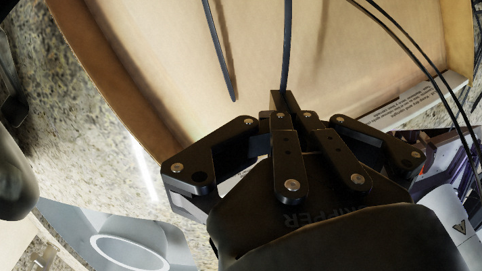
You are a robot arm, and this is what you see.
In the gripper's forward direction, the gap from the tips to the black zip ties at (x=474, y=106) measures 29 mm.
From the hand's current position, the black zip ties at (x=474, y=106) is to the right.
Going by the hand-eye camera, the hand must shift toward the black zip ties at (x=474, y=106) down.
